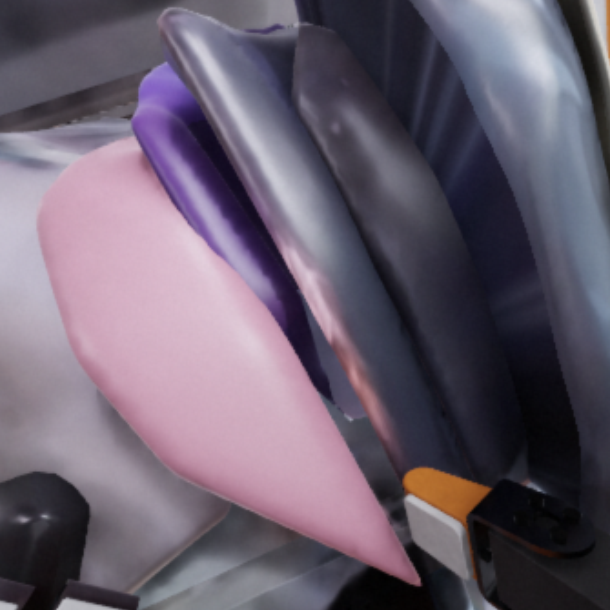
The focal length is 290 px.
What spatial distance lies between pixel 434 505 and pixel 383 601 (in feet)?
0.47

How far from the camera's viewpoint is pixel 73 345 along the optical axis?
0.367 feet

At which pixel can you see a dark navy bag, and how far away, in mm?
[452,84], 111 mm

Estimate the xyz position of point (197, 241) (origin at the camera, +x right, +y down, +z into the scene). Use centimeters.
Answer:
(-4.7, -2.4, 14.3)

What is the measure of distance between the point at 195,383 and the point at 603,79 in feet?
0.54

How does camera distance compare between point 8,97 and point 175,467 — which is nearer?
point 175,467

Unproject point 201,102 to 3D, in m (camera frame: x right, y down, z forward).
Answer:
(-0.040, -0.074, 0.138)

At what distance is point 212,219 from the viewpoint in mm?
149

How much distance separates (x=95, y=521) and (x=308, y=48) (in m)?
0.26

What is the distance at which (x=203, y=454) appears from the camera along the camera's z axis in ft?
0.32

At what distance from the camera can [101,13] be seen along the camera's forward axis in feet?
1.50

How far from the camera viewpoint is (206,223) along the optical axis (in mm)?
147

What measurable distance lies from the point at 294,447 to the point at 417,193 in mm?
121

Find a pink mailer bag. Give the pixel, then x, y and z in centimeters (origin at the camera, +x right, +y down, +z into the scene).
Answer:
(166, 348), at (-5.2, 2.0, 11.3)

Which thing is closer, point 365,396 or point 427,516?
point 427,516

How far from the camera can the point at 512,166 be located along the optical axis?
0.10 m

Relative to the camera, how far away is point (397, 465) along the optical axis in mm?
134

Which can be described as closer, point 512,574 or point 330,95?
point 512,574

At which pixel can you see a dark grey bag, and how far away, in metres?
(457, 323), 0.135 metres

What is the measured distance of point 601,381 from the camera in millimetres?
100
